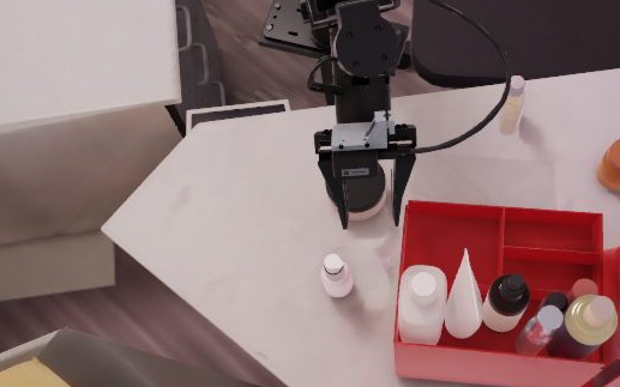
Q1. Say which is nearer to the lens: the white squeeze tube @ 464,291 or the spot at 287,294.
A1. the white squeeze tube @ 464,291

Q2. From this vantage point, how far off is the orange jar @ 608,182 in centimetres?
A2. 113.1 centimetres

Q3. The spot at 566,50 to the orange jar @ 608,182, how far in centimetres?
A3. 49.4 centimetres

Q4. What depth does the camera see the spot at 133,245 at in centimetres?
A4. 119.3 centimetres

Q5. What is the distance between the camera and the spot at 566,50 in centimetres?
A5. 155.3 centimetres

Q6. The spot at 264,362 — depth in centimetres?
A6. 111.4 centimetres

